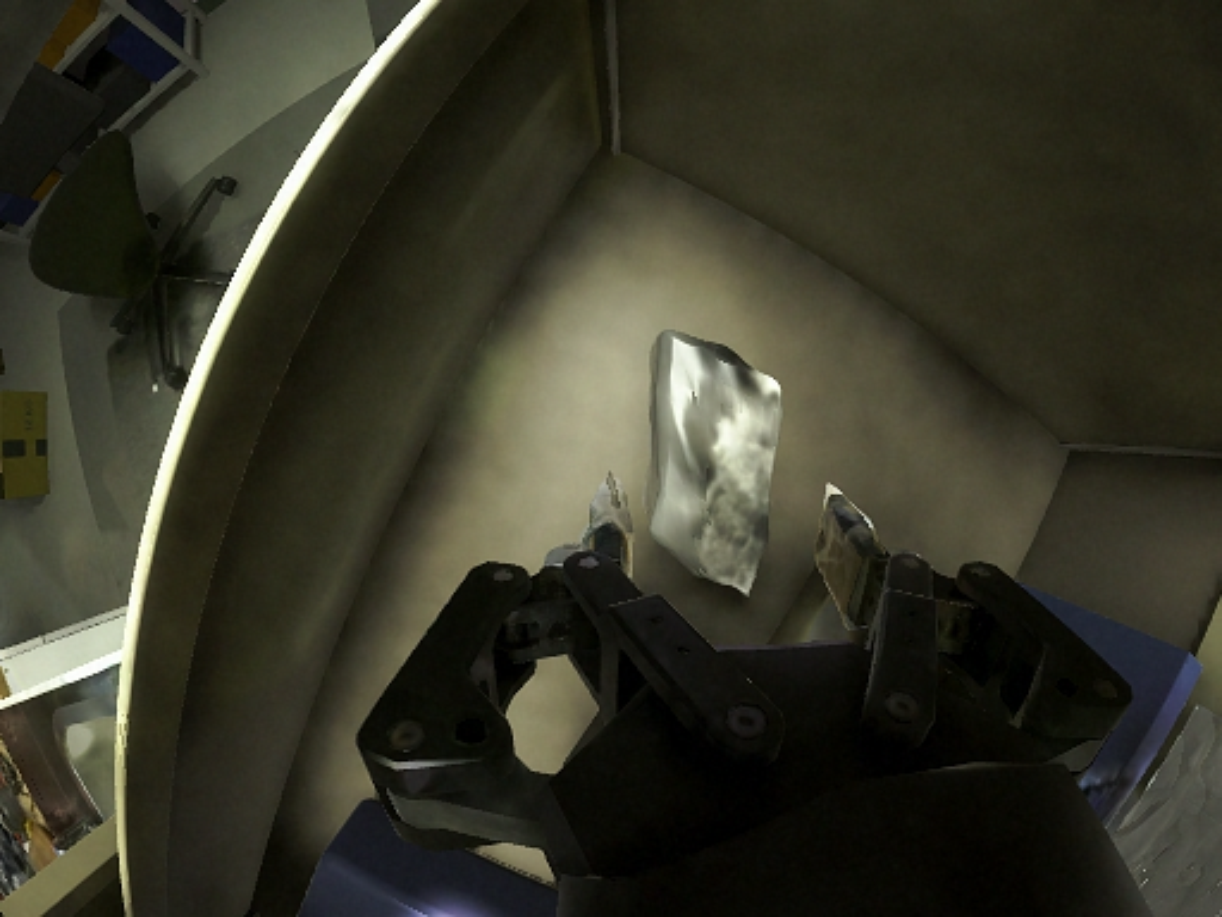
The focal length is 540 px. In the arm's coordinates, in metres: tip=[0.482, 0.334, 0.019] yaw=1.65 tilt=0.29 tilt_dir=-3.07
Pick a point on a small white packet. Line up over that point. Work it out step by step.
Small white packet: pixel (710, 385)
Going straight down, the gripper lands at: (717, 518)
Error right in the image ≈ -0.003 m
Error up in the image ≈ 0.044 m
Image right, in the arm's axes = (cos(yaw), sin(yaw)) = (cos(1.65), sin(1.65)) = (-0.079, 0.997)
Image up, in the arm's axes = (-sin(yaw), cos(yaw)) = (-0.997, -0.079)
Move = error right · image right + error up · image up = -0.003 · (-0.079, 0.997) + 0.044 · (-0.997, -0.079) = (-0.044, -0.006) m
Target = tip + move = (0.482, 0.334) + (-0.044, -0.006) = (0.438, 0.328) m
Length of the move = √((-0.044)² + (-0.006)²) = 0.044 m
Lined up already (within 0.02 m)? 0.044 ≥ 0.02, so no
